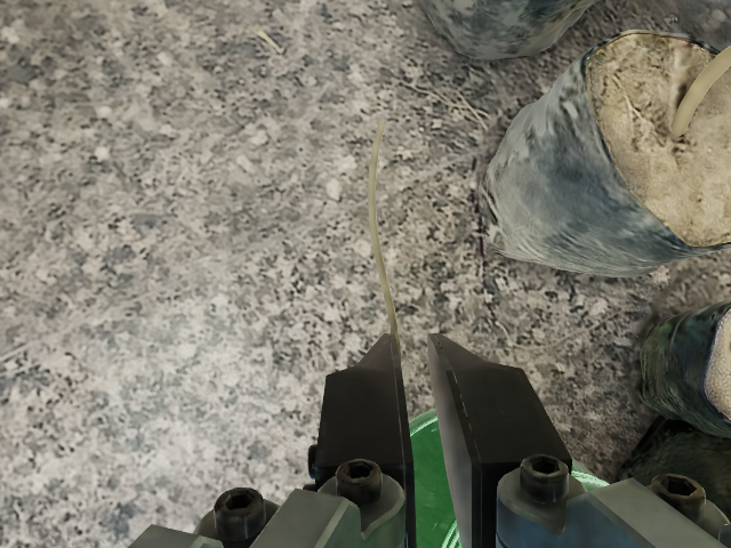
<question>How far must I push the gripper forward so the fingertips line up with the plant bag seen at (619, 163), in centimeters? Round it.</question>
<answer>15 centimetres</answer>
<question>Is the plant bag seen at (619, 163) sitting left or right of the fingertips?</question>
<answer>right</answer>
<question>Which way, up or down in the wrist camera picture, should the jaws move so they point straight at the plant bag seen at (619, 163)?</question>
<answer>up</answer>
